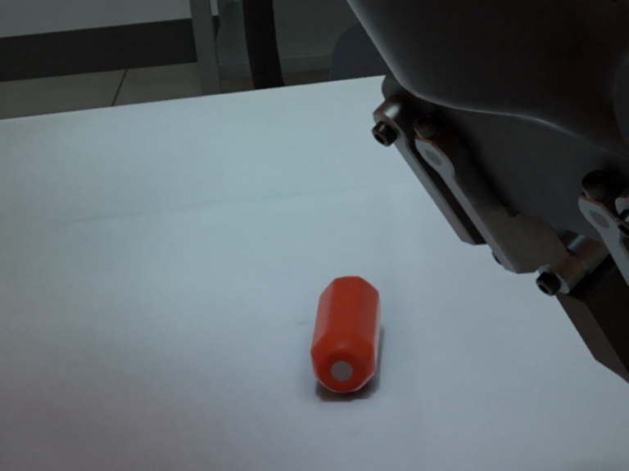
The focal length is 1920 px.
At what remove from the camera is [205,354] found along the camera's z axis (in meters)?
0.564

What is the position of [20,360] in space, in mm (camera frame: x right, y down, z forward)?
(-88, 37, 575)

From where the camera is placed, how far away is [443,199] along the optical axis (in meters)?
0.419

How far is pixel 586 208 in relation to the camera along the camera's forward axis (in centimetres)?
36.3

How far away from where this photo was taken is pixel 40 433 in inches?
20.78

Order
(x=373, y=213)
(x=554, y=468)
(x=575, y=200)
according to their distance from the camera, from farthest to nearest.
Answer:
1. (x=373, y=213)
2. (x=554, y=468)
3. (x=575, y=200)

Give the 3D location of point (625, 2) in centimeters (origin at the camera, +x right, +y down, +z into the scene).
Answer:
(5.8, -4.3, 35.7)

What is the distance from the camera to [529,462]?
48.2 cm

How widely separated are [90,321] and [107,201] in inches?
4.22

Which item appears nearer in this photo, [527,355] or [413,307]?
[527,355]

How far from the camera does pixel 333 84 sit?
2.612ft

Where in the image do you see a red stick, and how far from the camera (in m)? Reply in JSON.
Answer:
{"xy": [350, 317], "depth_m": 0.533}

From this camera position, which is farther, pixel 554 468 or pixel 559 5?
pixel 554 468

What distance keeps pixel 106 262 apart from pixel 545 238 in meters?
0.250

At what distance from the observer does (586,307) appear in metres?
0.428

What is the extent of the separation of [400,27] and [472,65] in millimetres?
15

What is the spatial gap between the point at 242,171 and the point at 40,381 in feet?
0.565

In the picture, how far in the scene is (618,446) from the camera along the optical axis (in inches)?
19.08
